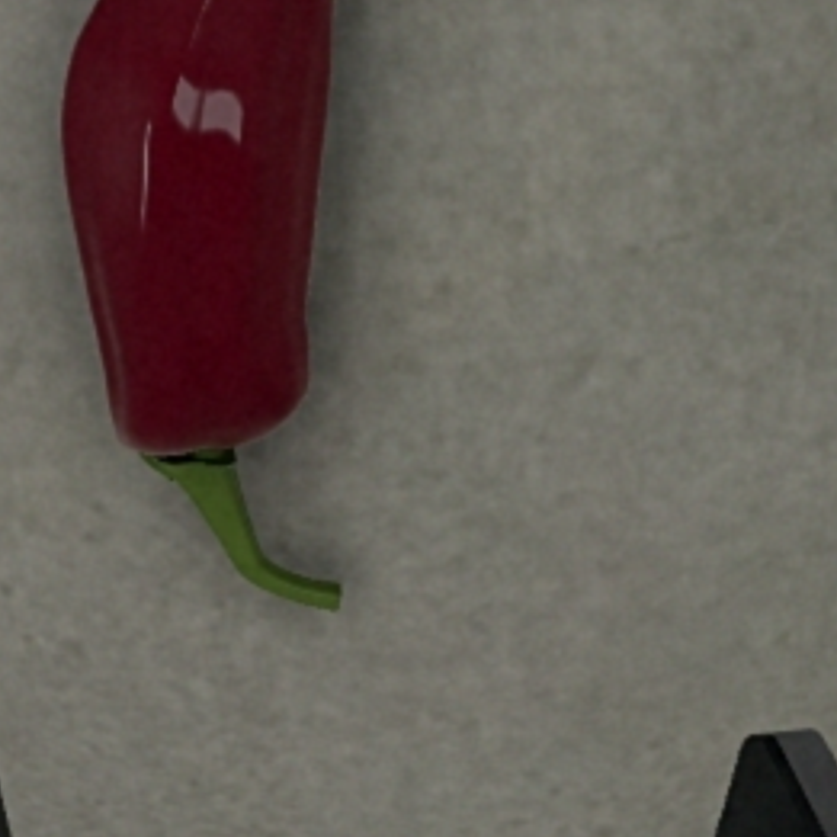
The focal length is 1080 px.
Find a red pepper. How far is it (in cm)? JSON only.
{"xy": [190, 30], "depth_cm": 15.4}
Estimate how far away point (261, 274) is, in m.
0.176
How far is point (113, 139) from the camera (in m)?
0.160
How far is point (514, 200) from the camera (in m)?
0.197
